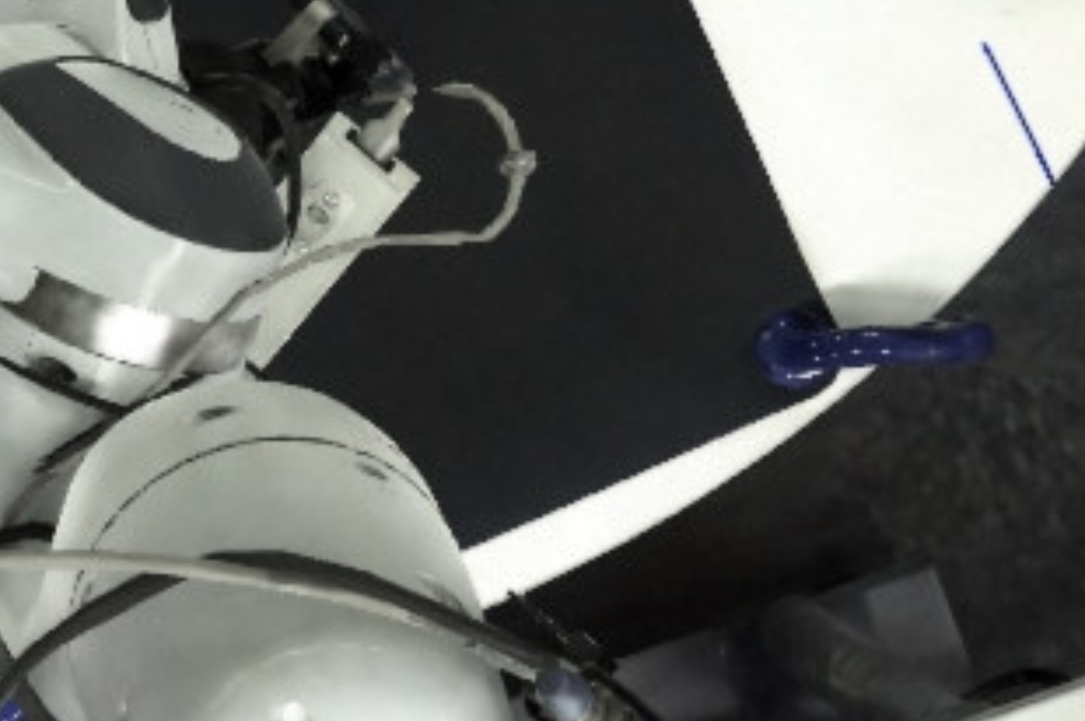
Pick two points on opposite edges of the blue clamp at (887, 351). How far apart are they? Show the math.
Actual span: about 9.6 cm
Edge pixels: (753, 346), (993, 356)
Apparent span = sqrt((993 - 753)^2 + (356 - 346)^2) = 240 px
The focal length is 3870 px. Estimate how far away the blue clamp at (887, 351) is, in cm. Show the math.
Distance = focal length * actual span / apparent span = 3870 * 9.6 / 240 = 154.8 cm
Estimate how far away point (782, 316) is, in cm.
158.2
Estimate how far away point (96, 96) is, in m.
1.26
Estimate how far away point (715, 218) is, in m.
1.59
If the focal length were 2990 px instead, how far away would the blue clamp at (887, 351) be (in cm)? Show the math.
Distance = focal length * actual span / apparent span = 2990 * 9.6 / 240 = 119.6 cm
